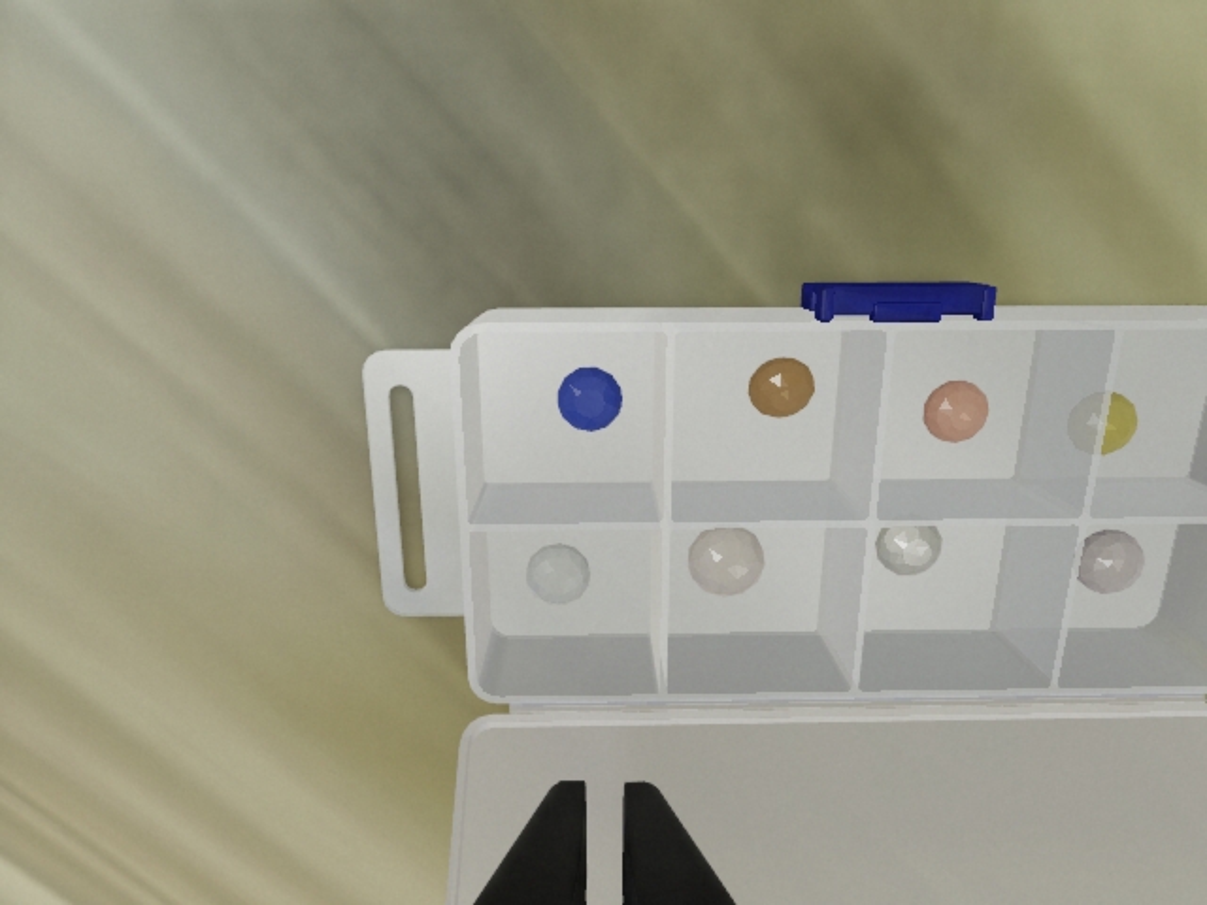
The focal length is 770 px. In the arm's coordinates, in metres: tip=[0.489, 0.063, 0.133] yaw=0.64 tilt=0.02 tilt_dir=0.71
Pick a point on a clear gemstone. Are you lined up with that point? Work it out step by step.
Clear gemstone: at (547, 583)
Spot straight below the gripper: (596, 555)
Error right in the picture ≈ -0.008 m
Error up in the picture ≈ -0.003 m
Picture right, in the arm's axes = (cos(yaw), sin(yaw)) = (cos(0.64), sin(0.64)) = (0.802, 0.597)
Picture up, in the arm's axes = (-sin(yaw), cos(yaw)) = (-0.597, 0.802)
Move = error right × picture right + error up × picture up = -0.008 × (0.802, 0.597) + (-0.003) × (-0.597, 0.802) = (-0.005, -0.007) m
New position = tip + move = (0.489, 0.063) + (-0.005, -0.007) = (0.484, 0.056) m
Distance to move = √((-0.005)² + (-0.007)²) = 0.009 m
Lined up (within 0.02 m)? 0.009 < 0.02, so yes
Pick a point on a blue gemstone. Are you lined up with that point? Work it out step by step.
Blue gemstone: at (593, 398)
Spot straight below the gripper: (596, 555)
Error right in the picture ≈ 0.000 m
Error up in the picture ≈ 0.031 m
Picture right, in the arm's axes = (cos(yaw), sin(yaw)) = (cos(0.64), sin(0.64)) = (0.802, 0.597)
Picture up, in the arm's axes = (-sin(yaw), cos(yaw)) = (-0.597, 0.802)
Move = error right × picture right + error up × picture up = 0.000 × (0.802, 0.597) + 0.031 × (-0.597, 0.802) = (-0.019, 0.025) m
New position = tip + move = (0.489, 0.063) + (-0.019, 0.025) = (0.470, 0.088) m
Distance to move = √((-0.019)² + 0.025²) = 0.031 m
Lined up (within 0.02 m)? 0.031 ≥ 0.02, so no
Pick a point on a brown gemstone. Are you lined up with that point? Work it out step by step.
Brown gemstone: at (777, 389)
Spot straight below the gripper: (596, 555)
Error right in the picture ≈ 0.031 m
Error up in the picture ≈ 0.033 m
Picture right, in the arm's axes = (cos(yaw), sin(yaw)) = (cos(0.64), sin(0.64)) = (0.802, 0.597)
Picture up, in the arm's axes = (-sin(yaw), cos(yaw)) = (-0.597, 0.802)
Move = error right × picture right + error up × picture up = 0.031 × (0.802, 0.597) + 0.033 × (-0.597, 0.802) = (0.005, 0.045) m
New position = tip + move = (0.489, 0.063) + (0.005, 0.045) = (0.494, 0.108) m
Distance to move = √(0.005² + 0.045²) = 0.045 m
Lined up (within 0.02 m)? 0.045 ≥ 0.02, so no
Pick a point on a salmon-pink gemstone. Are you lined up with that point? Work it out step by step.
Salmon-pink gemstone: at (953, 419)
Spot straight below the gripper: (596, 555)
Error right in the picture ≈ 0.062 m
Error up in the picture ≈ 0.028 m
Picture right, in the arm's axes = (cos(yaw), sin(yaw)) = (cos(0.64), sin(0.64)) = (0.802, 0.597)
Picture up, in the arm's axes = (-sin(yaw), cos(yaw)) = (-0.597, 0.802)
Move = error right × picture right + error up × picture up = 0.062 × (0.802, 0.597) + 0.028 × (-0.597, 0.802) = (0.033, 0.059) m
New position = tip + move = (0.489, 0.063) + (0.033, 0.059) = (0.522, 0.122) m
Distance to move = √(0.033² + 0.059²) = 0.068 m
Lined up (within 0.02 m)? 0.068 ≥ 0.02, so no
